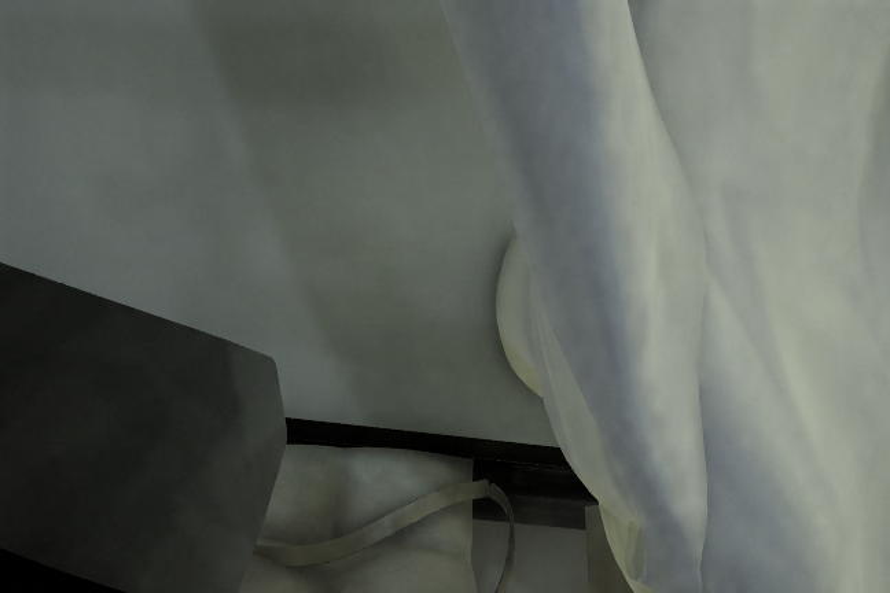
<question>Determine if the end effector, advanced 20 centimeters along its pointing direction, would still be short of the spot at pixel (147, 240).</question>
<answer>Yes.</answer>
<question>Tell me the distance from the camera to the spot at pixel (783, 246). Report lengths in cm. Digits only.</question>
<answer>29.5</answer>
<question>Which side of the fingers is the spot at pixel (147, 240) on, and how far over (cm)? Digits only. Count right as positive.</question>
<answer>-19.3</answer>
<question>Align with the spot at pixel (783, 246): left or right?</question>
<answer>right</answer>
